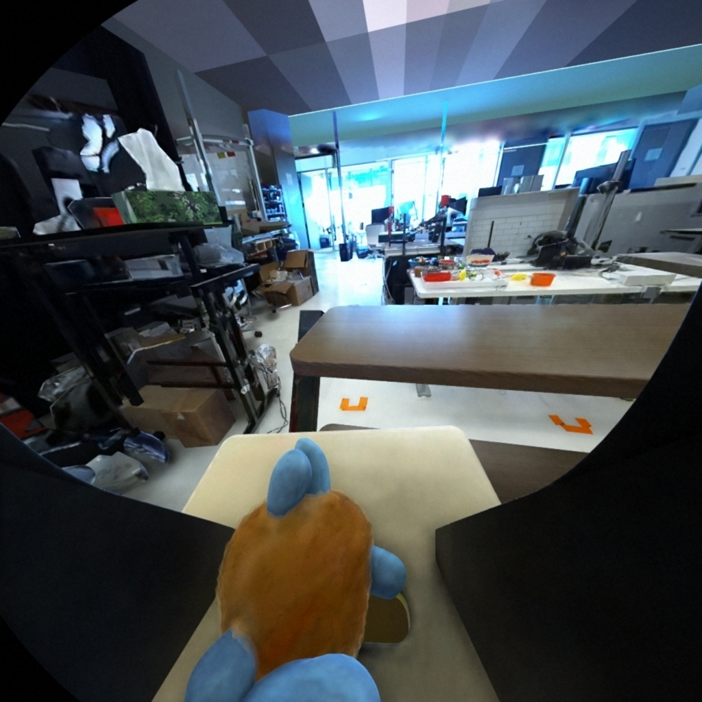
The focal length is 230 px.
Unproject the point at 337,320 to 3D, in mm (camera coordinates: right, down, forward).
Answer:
(-16, -36, 267)

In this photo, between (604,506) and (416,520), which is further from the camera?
(416,520)

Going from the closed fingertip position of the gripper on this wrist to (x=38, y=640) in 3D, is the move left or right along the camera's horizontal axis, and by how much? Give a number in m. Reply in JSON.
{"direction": "left", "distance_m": 0.040}

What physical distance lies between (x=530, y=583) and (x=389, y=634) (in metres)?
0.15

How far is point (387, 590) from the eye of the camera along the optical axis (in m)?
0.07

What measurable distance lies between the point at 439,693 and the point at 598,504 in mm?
79

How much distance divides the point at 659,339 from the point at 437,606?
0.839ft

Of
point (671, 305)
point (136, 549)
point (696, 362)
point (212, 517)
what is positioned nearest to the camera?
point (696, 362)

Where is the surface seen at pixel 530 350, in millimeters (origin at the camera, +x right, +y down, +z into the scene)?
(140, 0, 178)

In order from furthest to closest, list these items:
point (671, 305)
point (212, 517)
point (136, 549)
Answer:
point (671, 305) → point (212, 517) → point (136, 549)

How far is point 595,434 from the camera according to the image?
1.05 meters

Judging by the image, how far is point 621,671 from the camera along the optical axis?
2.9 centimetres

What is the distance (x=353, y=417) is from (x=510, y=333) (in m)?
1.10

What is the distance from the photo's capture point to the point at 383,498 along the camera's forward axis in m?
0.11

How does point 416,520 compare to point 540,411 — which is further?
point 540,411

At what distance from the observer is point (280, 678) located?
0.05m

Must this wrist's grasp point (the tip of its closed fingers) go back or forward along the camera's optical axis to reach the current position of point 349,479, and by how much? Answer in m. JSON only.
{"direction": "forward", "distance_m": 0.029}

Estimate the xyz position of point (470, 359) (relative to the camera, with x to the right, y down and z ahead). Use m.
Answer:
(0.091, 0.007, 0.173)

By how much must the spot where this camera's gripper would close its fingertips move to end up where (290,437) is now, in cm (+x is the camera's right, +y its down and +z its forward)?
(-3.2, -1.9, 5.5)

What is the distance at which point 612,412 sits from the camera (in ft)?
3.77

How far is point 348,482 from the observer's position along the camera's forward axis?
0.11 m

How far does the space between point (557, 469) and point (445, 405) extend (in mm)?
1111

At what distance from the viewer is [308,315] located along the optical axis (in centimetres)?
29.4

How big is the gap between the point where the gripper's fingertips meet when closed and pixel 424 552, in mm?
35

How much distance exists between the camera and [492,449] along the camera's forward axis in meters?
0.25

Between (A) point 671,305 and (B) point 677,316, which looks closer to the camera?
(B) point 677,316

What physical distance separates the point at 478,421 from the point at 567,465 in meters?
1.06
